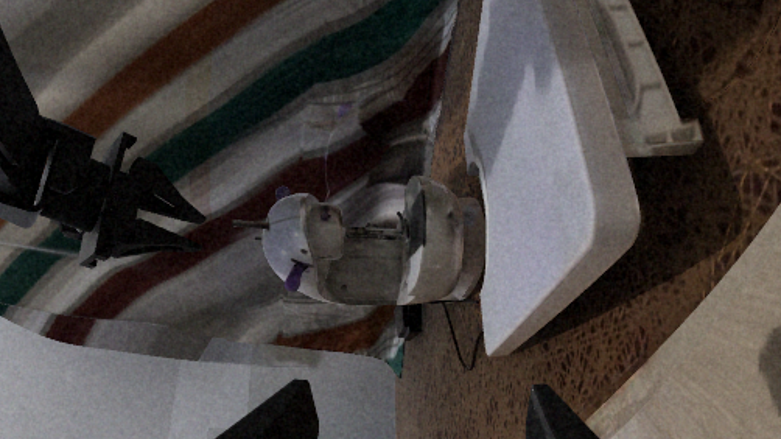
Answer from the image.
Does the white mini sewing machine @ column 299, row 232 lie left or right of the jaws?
I'm going with left.
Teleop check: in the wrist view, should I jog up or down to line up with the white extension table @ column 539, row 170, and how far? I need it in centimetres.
0.9 cm up in the tool frame.
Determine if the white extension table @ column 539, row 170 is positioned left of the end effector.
no
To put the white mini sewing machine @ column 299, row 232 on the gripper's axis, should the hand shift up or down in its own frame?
It's down in the gripper's frame.
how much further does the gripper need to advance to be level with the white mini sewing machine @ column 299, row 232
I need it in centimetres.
Looks like 24.4 cm.
